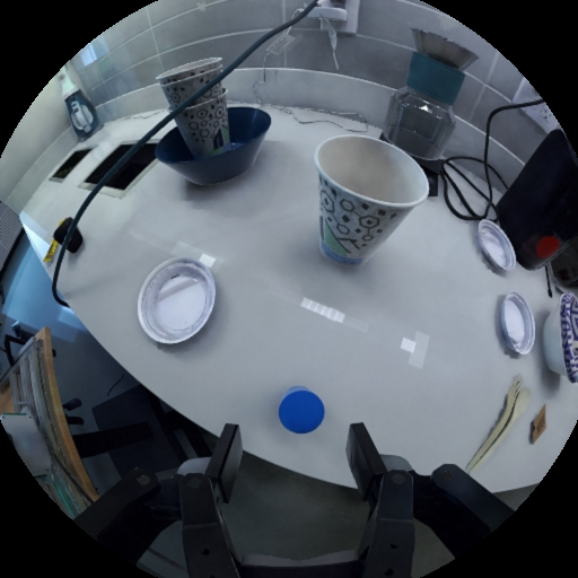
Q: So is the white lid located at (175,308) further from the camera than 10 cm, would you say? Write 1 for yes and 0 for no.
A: 1
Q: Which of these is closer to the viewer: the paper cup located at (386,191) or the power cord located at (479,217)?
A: The nearer one is the paper cup.
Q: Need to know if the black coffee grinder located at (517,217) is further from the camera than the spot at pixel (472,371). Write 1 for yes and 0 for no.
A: 1
